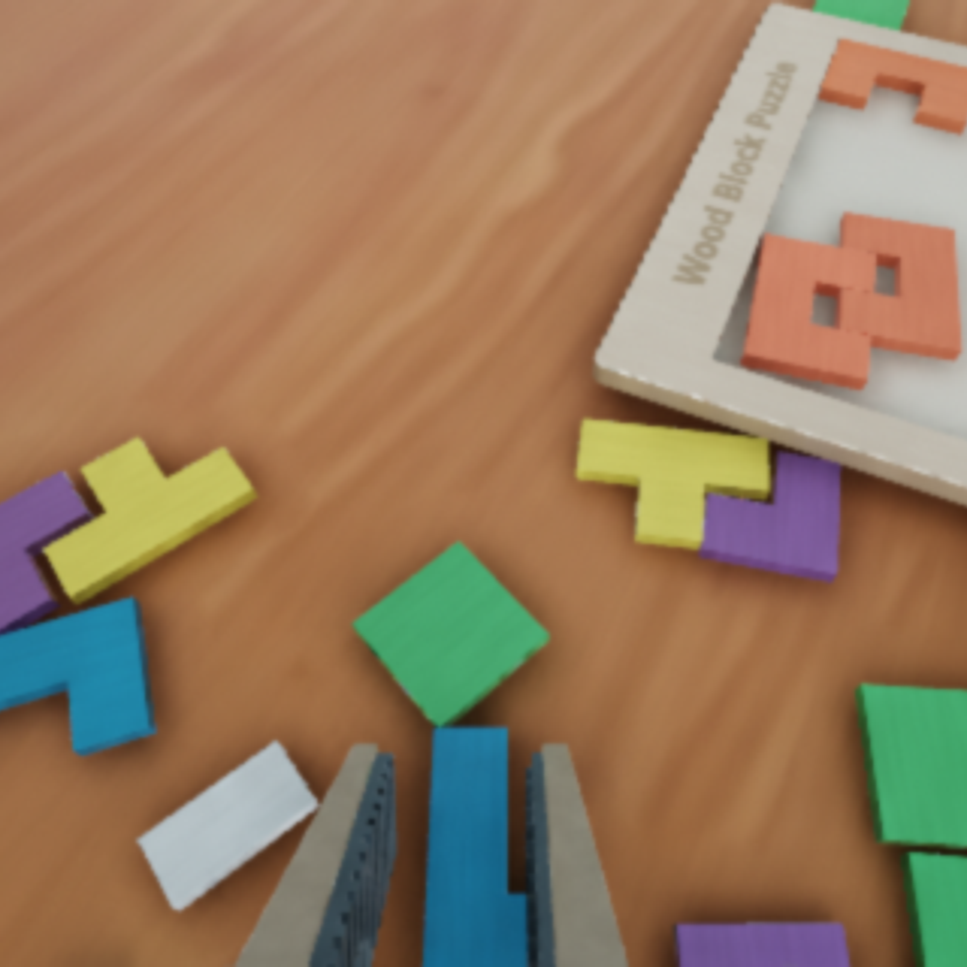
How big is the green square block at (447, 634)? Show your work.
Real size ≈ 3.0 cm
Edge pixels: (395, 679), (504, 587)
Size in the image = √((504 − 395)² + (679 − 587)²) = 143 px
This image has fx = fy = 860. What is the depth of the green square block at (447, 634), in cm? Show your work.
Depth = focal length × real size ÷ size in the image = 860 × 3.0 ÷ 143 = 18.0 cm
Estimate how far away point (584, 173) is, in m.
0.26
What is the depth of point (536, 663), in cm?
18.3
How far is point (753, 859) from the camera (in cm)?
16.3
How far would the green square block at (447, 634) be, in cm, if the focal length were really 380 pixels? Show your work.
Depth = focal length × real size ÷ size in the image = 380 × 3.0 ÷ 143 = 8.0 cm
